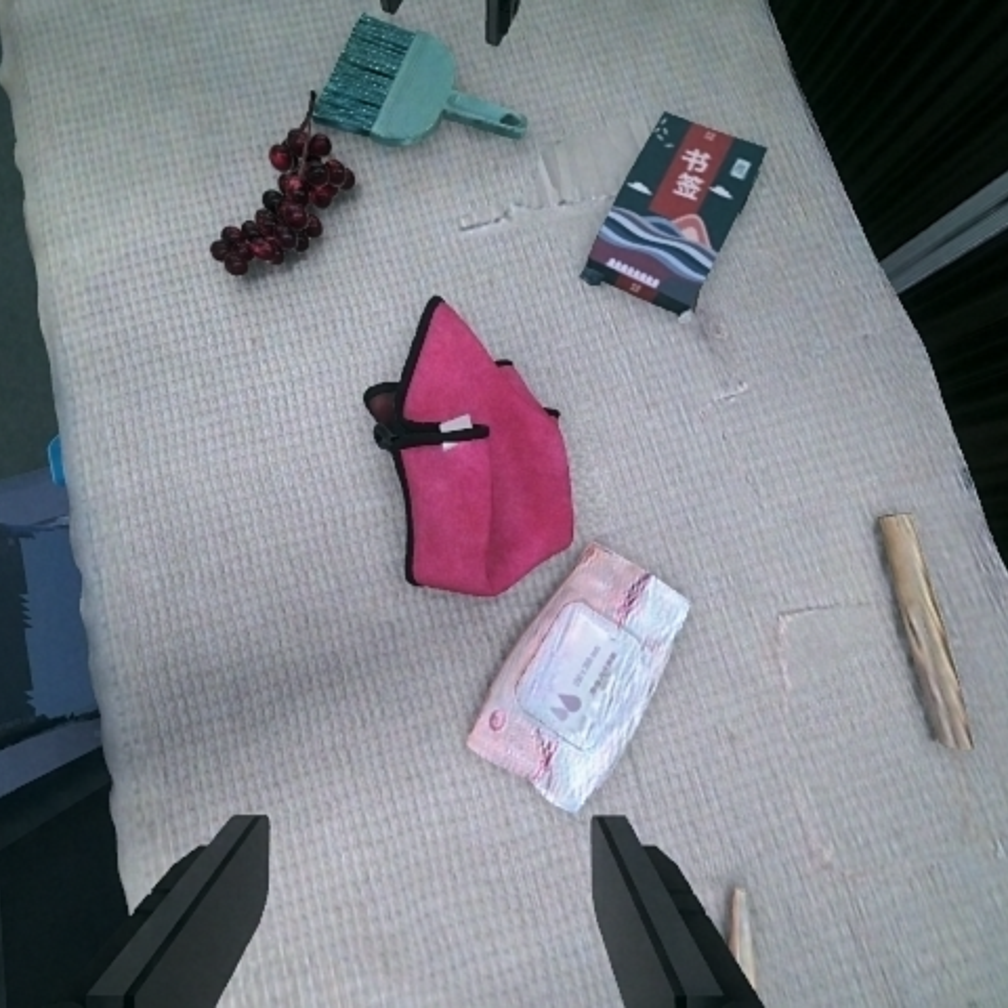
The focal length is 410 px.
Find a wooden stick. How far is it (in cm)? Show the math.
Location: (918, 580)
Edges: (892, 515), (959, 749)
Span in the image = √((959 - 892)² + (749 - 515)²) = 243 px
Physical span ≈ 17.0 cm
Depth = focal length × physical span / span in the image = 410 × 17.0 / 243 = 28.7 cm
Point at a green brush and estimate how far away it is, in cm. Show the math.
Location: (414, 78)
Edges: (336, 66), (527, 128)
Span in the image = √((527 - 336)² + (128 - 66)²) = 201 px
Physical span ≈ 18.7 cm
Depth = focal length × physical span / span in the image = 410 × 18.7 / 201 = 38.1 cm
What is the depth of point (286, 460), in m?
0.34
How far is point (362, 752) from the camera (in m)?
0.31
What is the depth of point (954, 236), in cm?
47.8
